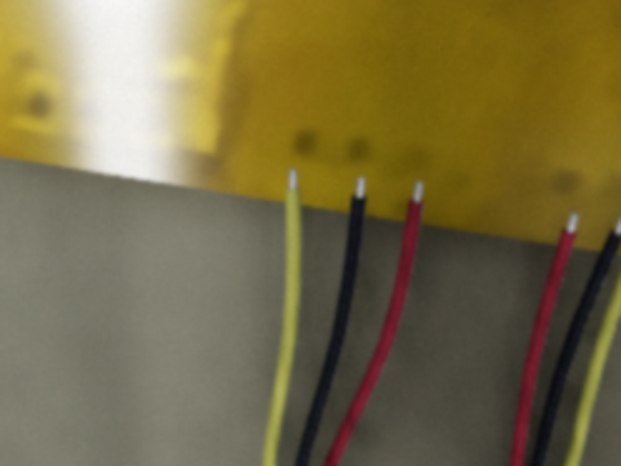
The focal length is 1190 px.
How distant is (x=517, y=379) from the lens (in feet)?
0.392

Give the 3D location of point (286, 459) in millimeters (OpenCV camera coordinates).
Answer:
(-2, 23, 122)

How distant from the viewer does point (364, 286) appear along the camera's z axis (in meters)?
0.115

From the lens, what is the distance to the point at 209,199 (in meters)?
0.111

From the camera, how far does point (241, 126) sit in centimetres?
10.5

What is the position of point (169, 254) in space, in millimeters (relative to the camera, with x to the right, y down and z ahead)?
(-13, 2, 113)

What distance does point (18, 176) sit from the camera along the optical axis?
0.358 feet

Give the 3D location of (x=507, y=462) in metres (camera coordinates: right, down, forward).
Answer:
(0.020, 0.023, 0.123)

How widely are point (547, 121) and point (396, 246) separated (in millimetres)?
18

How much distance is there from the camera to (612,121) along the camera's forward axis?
106mm

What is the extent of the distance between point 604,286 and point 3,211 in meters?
0.057

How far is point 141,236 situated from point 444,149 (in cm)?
2.9

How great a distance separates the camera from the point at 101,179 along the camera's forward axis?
0.109 m

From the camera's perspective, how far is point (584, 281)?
0.116 meters

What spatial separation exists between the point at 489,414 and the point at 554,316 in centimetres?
1.2

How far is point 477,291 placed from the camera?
0.379 feet

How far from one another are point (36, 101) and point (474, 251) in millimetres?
43
